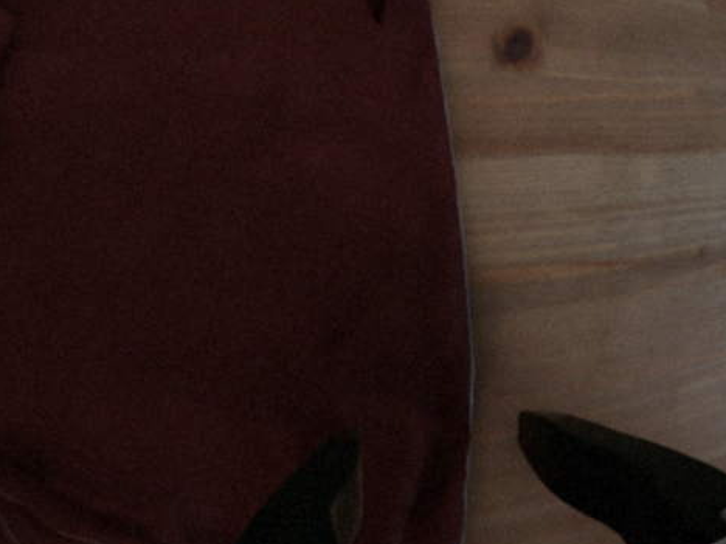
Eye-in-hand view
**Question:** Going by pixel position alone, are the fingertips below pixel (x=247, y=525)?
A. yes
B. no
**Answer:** B. no

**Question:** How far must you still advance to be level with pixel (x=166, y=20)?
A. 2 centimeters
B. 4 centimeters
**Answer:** A. 2 centimeters

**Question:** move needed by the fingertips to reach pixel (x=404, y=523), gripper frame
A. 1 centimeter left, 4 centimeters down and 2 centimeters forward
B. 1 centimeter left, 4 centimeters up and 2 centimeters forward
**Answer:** A. 1 centimeter left, 4 centimeters down and 2 centimeters forward

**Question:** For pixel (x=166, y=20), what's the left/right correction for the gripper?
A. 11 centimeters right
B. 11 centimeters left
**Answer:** B. 11 centimeters left

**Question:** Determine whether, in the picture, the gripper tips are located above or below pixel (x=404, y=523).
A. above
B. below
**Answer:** A. above

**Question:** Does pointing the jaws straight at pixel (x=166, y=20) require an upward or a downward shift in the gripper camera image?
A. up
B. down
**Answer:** A. up

